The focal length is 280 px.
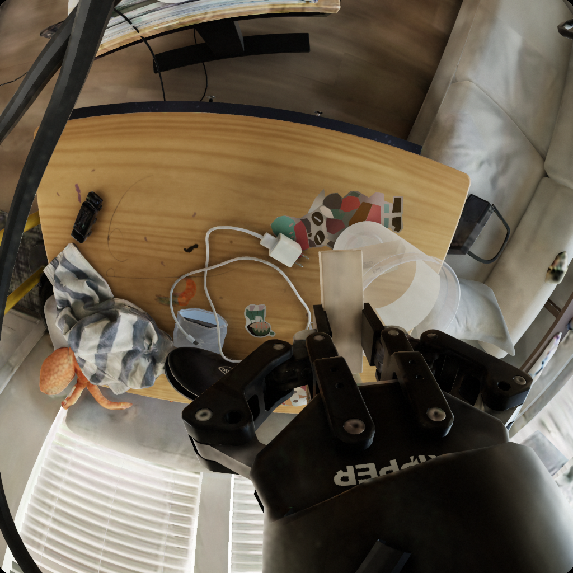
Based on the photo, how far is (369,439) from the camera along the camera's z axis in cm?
6.3

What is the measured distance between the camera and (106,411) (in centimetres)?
97.8

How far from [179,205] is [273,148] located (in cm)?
12.9

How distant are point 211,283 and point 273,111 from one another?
0.607m

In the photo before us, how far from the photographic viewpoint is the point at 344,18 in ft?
2.562

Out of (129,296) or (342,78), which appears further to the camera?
(342,78)

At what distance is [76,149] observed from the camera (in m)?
0.249

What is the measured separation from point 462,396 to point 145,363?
37.7 cm

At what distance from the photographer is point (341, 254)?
149 millimetres

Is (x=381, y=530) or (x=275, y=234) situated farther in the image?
(x=275, y=234)

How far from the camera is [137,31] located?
333mm

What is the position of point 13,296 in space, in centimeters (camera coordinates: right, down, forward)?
(-148.2, 5.3, 98.1)

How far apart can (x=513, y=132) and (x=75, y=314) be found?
1469 mm

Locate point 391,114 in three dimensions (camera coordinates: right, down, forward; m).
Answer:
(0.480, -0.780, 1.028)

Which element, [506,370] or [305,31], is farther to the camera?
[305,31]

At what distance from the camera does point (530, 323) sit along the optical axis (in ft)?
3.033

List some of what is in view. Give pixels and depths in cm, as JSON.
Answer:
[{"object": "black case", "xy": [479, 214], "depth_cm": 80.4}, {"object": "black toy vehicle", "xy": [87, 212], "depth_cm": 27.7}, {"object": "grey striped cloth", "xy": [98, 323], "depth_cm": 30.3}, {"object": "plush octopus", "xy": [61, 360], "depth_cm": 84.9}, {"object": "white charging cable", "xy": [266, 238], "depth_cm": 31.3}]

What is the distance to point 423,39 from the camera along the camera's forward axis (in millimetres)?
811
